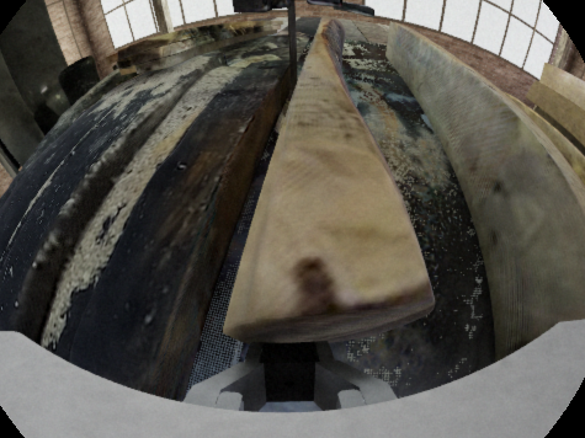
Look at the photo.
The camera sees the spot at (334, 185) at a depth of 8 cm.
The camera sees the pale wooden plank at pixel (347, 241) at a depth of 7 cm.
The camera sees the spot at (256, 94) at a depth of 26 cm.
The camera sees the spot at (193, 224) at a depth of 15 cm.
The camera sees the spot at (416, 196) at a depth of 22 cm.
